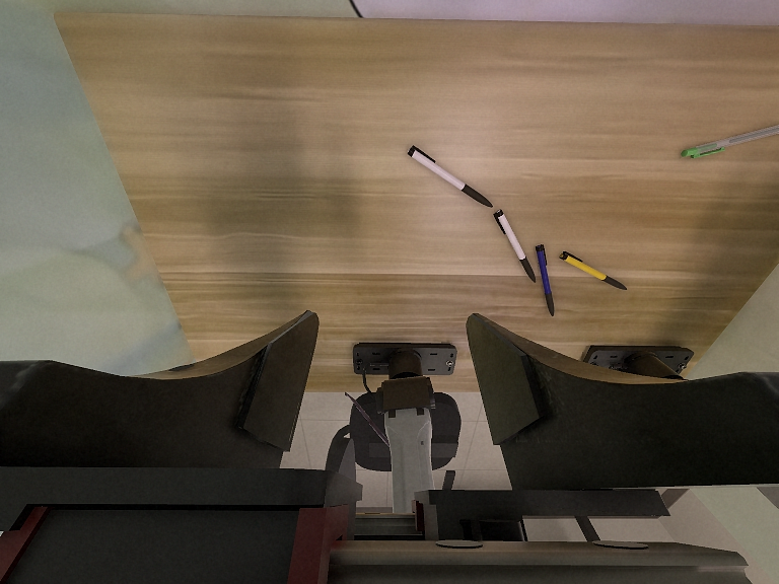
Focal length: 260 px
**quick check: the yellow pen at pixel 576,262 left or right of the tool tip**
right

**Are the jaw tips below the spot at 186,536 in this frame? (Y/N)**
N

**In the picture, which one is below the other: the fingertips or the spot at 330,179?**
the fingertips

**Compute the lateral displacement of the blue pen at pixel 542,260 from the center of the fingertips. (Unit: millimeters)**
245 millimetres right

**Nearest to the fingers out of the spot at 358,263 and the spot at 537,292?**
the spot at 358,263

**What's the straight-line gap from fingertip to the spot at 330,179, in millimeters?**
295 millimetres

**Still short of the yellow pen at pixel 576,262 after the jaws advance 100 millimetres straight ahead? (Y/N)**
Y

